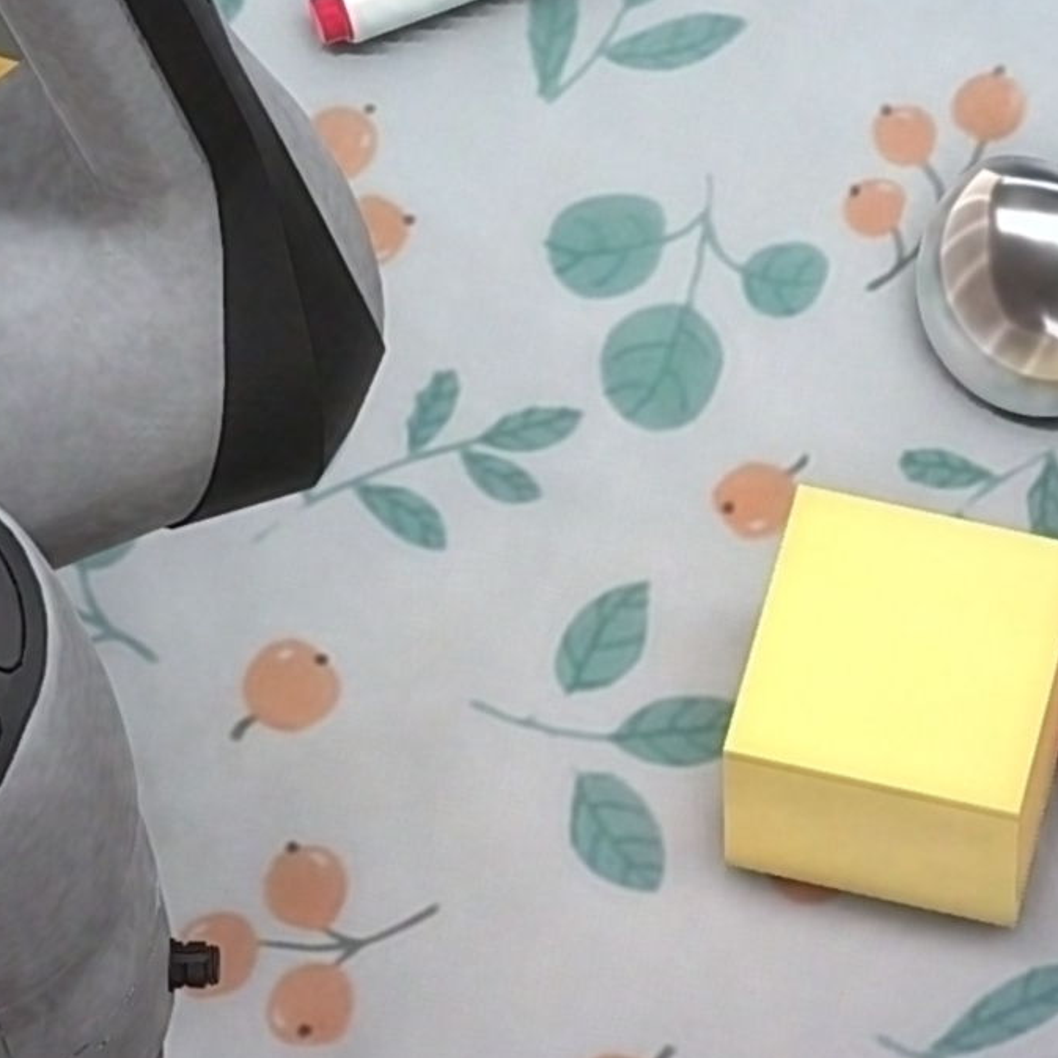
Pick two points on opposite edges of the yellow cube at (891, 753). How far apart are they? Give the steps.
Physical size: about 9.6 cm
Edge pixels: (860, 894), (944, 515)
Size in the image = sqrt((944 - 860)^2 + (894 - 515)^2) = 388 px
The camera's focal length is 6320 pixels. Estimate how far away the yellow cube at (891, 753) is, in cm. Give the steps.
Depth = focal length * physical size / size in the image = 6320 * 9.6 / 388 = 156.4 cm
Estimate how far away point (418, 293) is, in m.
1.592
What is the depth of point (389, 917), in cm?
151.4
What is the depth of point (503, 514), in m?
1.564
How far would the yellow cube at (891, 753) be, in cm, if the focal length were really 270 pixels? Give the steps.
Depth = focal length * physical size / size in the image = 270 * 9.6 / 388 = 6.7 cm
